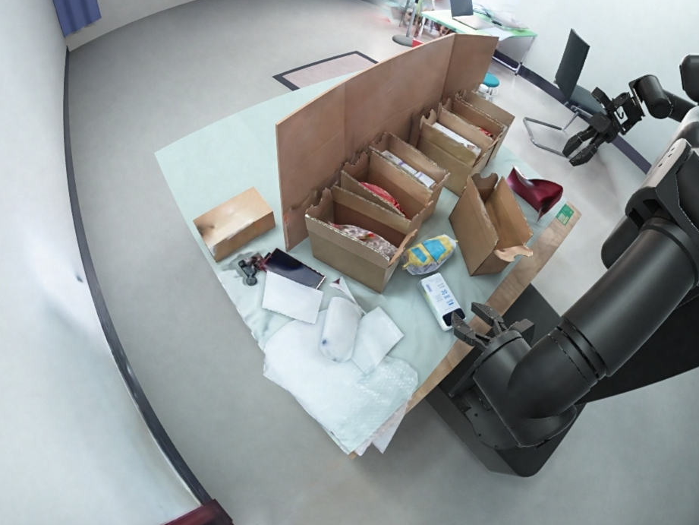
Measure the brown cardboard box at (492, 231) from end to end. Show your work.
Real span: about 27.9 cm
Edges: (472, 175), (506, 267)
Span in pixels = sqrt((506 - 472)^2 + (267 - 175)^2) = 98 px
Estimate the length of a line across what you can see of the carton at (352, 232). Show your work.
Real span: about 26.3 cm
Edges: (307, 208), (399, 259)
Span in pixels = sqrt((399 - 307)^2 + (259 - 208)^2) = 105 px
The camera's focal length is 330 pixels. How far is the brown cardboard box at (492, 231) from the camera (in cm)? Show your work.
Distance = focal length * real span / span in pixels = 330 * 27.9 / 98 = 93.9 cm
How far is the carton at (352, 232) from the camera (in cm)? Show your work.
Distance = focal length * real span / span in pixels = 330 * 26.3 / 105 = 82.7 cm
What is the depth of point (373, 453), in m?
1.09
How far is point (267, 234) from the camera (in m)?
0.88
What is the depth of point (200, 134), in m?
1.05
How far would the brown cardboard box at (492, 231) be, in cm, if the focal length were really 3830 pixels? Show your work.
Distance = focal length * real span / span in pixels = 3830 * 27.9 / 98 = 1090.4 cm
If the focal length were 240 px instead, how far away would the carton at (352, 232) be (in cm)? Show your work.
Distance = focal length * real span / span in pixels = 240 * 26.3 / 105 = 60.1 cm
